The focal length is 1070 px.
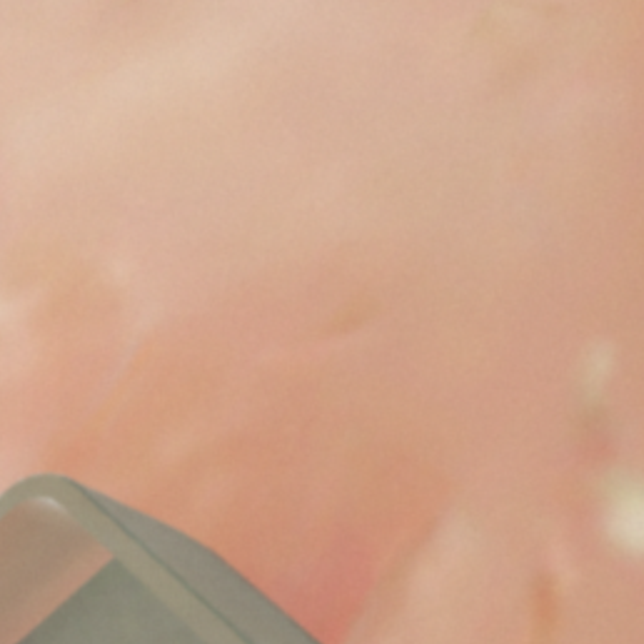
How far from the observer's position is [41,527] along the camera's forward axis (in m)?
0.18

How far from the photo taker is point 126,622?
195mm

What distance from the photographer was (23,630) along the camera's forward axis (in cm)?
20.3

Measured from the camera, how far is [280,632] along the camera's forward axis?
16.9 centimetres

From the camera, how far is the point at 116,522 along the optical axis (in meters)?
0.17

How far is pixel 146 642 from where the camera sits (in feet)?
0.63
